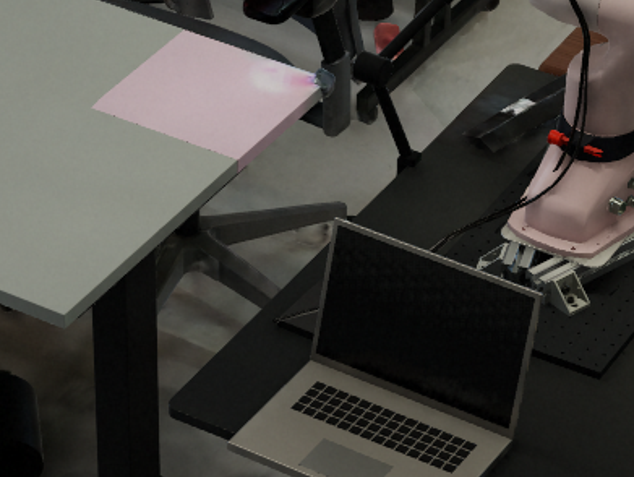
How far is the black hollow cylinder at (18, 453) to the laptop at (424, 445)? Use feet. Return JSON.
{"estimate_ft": 4.6}
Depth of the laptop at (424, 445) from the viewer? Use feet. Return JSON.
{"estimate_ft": 13.3}
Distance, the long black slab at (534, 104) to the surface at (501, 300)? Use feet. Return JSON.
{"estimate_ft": 2.5}
